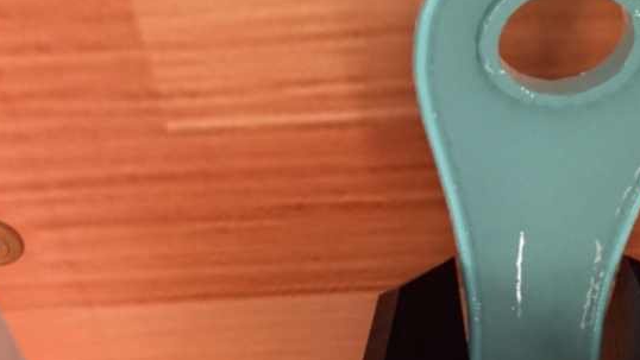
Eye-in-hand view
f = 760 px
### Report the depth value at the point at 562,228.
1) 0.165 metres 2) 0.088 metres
2

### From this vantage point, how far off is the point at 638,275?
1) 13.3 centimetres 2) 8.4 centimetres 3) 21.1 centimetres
2

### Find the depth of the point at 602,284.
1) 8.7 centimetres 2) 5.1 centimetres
1

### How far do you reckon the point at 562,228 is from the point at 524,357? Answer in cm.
1.7 centimetres

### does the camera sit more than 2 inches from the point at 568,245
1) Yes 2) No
1

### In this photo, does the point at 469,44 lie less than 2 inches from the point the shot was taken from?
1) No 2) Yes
1

